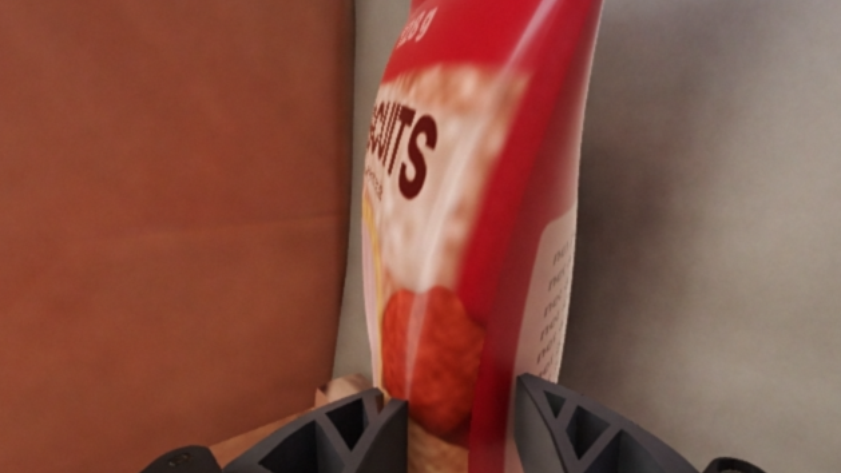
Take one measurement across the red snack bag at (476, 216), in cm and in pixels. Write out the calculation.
Real span ~ 6.7 cm
Endpoints: (362, 205), (576, 227)
Span in pixels = sqrt((576 - 362)**2 + (227 - 205)**2) = 215 px
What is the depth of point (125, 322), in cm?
23.5
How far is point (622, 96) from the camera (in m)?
0.155
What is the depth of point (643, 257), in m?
0.158
